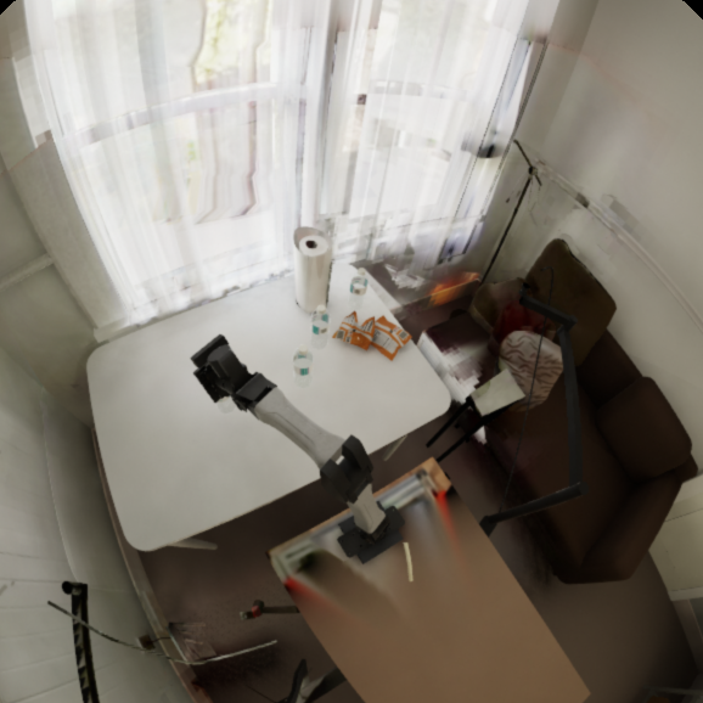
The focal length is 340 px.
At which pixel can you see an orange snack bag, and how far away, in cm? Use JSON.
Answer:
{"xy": [352, 328], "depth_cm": 119.9}

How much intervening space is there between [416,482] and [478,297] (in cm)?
126.0

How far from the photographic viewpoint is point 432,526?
93.3 centimetres

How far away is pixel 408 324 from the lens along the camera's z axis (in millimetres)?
2371

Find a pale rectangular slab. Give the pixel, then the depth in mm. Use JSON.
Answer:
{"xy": [506, 386], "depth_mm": 1424}

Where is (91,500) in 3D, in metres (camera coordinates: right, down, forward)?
(-1.210, 0.678, 1.154)

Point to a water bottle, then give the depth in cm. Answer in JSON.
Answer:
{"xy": [304, 369], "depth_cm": 100.1}

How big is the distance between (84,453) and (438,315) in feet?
7.950

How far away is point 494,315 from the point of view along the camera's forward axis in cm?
182.3

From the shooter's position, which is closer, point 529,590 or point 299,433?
point 299,433

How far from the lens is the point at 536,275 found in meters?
1.733

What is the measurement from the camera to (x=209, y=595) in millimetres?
1270

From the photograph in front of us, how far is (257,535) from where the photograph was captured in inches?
58.57

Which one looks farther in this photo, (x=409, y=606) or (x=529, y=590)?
(x=529, y=590)

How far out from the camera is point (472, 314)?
198.2cm

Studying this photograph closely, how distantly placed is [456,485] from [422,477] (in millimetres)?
893

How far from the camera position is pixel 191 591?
126.2 cm

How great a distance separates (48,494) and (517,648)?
173.3 centimetres

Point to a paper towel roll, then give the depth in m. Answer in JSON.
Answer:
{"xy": [311, 275], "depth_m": 1.129}

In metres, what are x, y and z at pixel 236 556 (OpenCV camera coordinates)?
(-0.571, 1.010, 1.410)

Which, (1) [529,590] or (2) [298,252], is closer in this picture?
(2) [298,252]
